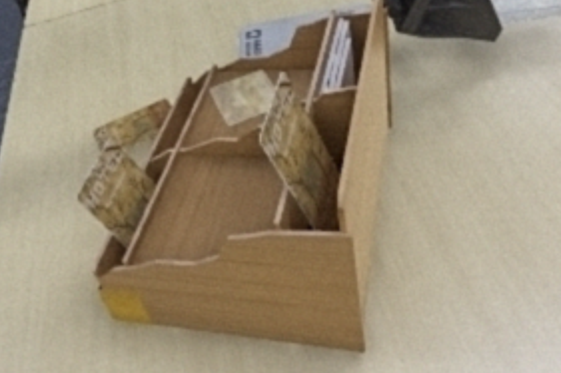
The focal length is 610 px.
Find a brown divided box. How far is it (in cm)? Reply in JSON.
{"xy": [298, 288], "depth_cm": 30.9}
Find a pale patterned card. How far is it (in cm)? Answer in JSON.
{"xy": [250, 102], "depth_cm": 42.7}
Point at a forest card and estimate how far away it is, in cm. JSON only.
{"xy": [290, 152], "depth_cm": 30.0}
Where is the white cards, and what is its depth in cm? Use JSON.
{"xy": [340, 70], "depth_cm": 36.9}
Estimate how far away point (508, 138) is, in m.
0.427
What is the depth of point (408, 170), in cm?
42.6
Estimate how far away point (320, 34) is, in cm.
42.0
